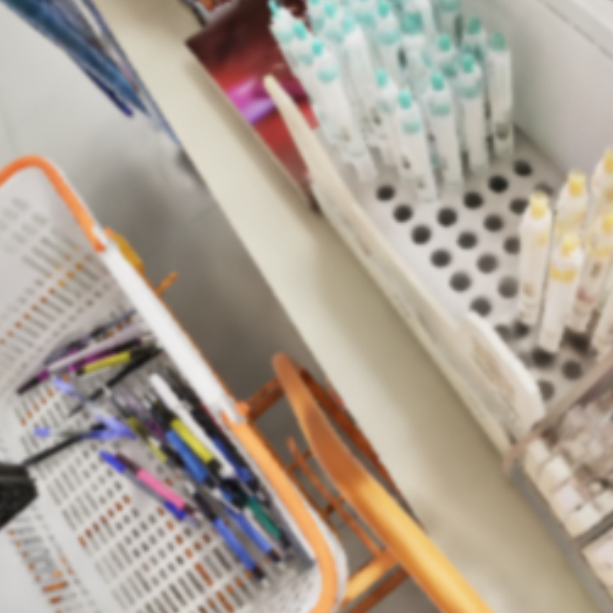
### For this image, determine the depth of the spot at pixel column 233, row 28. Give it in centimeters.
approximately 58.4 centimeters

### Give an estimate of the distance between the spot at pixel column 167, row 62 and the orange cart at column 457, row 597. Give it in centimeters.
approximately 58.4 centimeters

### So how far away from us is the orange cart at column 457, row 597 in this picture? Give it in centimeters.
approximately 31.6 centimeters

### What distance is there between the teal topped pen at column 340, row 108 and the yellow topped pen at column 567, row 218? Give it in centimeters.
approximately 14.5 centimeters

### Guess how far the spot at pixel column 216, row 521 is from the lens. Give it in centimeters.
approximately 63.1 centimeters

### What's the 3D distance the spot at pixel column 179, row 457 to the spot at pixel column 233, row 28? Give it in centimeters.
approximately 43.3 centimeters

